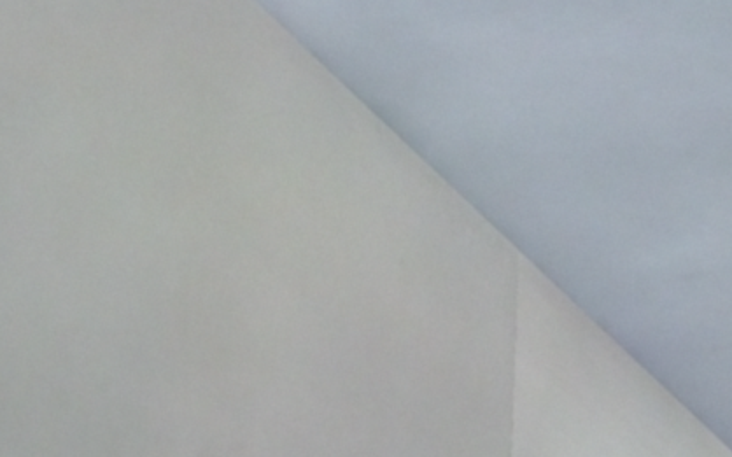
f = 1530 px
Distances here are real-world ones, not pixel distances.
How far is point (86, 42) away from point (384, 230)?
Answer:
~21.7 centimetres
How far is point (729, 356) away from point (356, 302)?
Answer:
~36.2 centimetres
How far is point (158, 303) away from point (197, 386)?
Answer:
~3.7 centimetres
